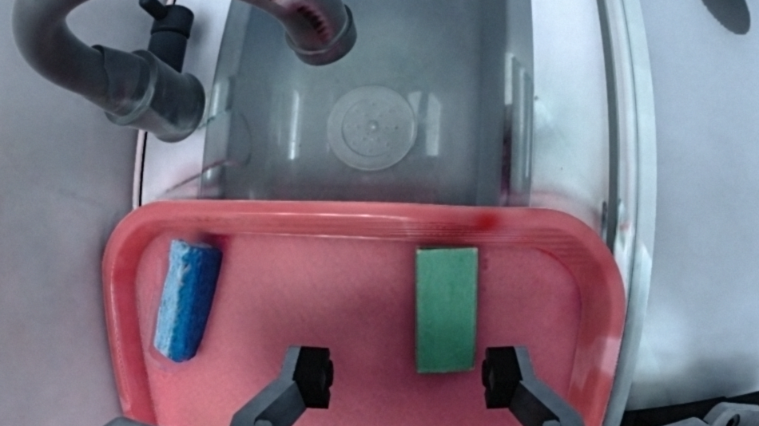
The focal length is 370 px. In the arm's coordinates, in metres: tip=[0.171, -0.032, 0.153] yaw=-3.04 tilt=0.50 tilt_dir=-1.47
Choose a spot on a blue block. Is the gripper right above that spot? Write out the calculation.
Blue block: pixel (191, 320)
Spot straight below the gripper: (408, 316)
Gap right in the image ≈ -0.114 m
Gap up in the image ≈ -0.001 m
Image right, in the arm's axes = (cos(yaw), sin(yaw)) = (cos(-3.04), sin(-3.04)) = (-0.995, -0.101)
Image up, in the arm's axes = (-sin(yaw), cos(yaw)) = (0.101, -0.995)
Move = gap right · image right + gap up · image up = -0.114 · (-0.995, -0.101) + (-0.001) · (0.101, -0.995) = (0.113, 0.013) m
Goal = tip + move = (0.171, -0.032) + (0.113, 0.013) = (0.284, -0.019) m
Length of the move = √(0.113² + 0.013²) = 0.114 m
Lined up (within 0.02 m)? 0.114 ≥ 0.02, so no
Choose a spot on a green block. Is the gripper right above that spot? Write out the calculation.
Green block: pixel (447, 323)
Spot straight below the gripper: (408, 316)
Gap right in the image ≈ 0.019 m
Gap up in the image ≈ 0.001 m
Image right, in the arm's axes = (cos(yaw), sin(yaw)) = (cos(-3.04), sin(-3.04)) = (-0.995, -0.101)
Image up, in the arm's axes = (-sin(yaw), cos(yaw)) = (0.101, -0.995)
Move = gap right · image right + gap up · image up = 0.019 · (-0.995, -0.101) + 0.001 · (0.101, -0.995) = (-0.019, -0.003) m
Goal = tip + move = (0.171, -0.032) + (-0.019, -0.003) = (0.152, -0.035) m
Length of the move = √((-0.019)² + (-0.003)²) = 0.019 m
Lined up (within 0.02 m)? 0.019 < 0.02, so yes
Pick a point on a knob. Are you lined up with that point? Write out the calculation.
Knob: pixel (167, 17)
Spot straight below the gripper: (408, 316)
Gap right in the image ≈ -0.133 m
Gap up in the image ≈ 0.165 m
Image right, in the arm's axes = (cos(yaw), sin(yaw)) = (cos(-3.04), sin(-3.04)) = (-0.995, -0.101)
Image up, in the arm's axes = (-sin(yaw), cos(yaw)) = (0.101, -0.995)
Move = gap right · image right + gap up · image up = -0.133 · (-0.995, -0.101) + 0.165 · (0.101, -0.995) = (0.149, -0.151) m
Goal = tip + move = (0.171, -0.032) + (0.149, -0.151) = (0.320, -0.183) m
Length of the move = √(0.149² + (-0.151)²) = 0.212 m
Lined up (within 0.02 m)? 0.212 ≥ 0.02, so no
